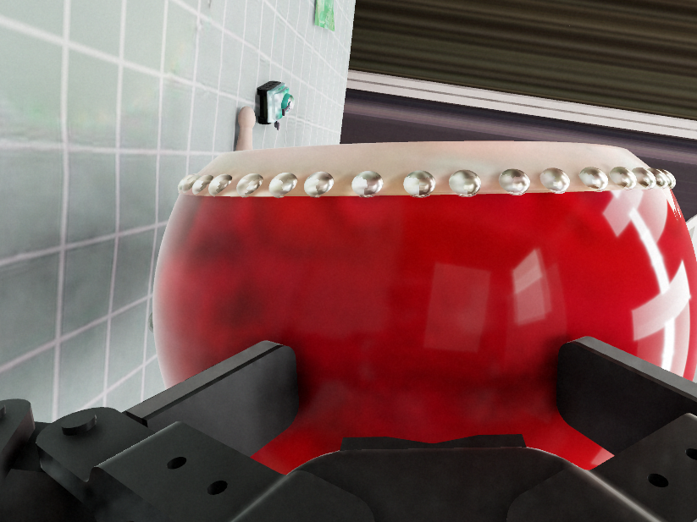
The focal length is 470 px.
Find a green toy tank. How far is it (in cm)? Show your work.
Pixel: (273, 102)
Opposite edges: (274, 81), (276, 127)
Apparent size = sqrt((276 - 274)^2 + (127 - 81)^2) = 46 px
Real size ≈ 4.4 cm
Distance = focal length * real size / apparent size = 470 * 4.4 / 46 = 45.0 cm
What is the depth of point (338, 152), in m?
0.139
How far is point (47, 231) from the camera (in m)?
0.211
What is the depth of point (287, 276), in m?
0.125
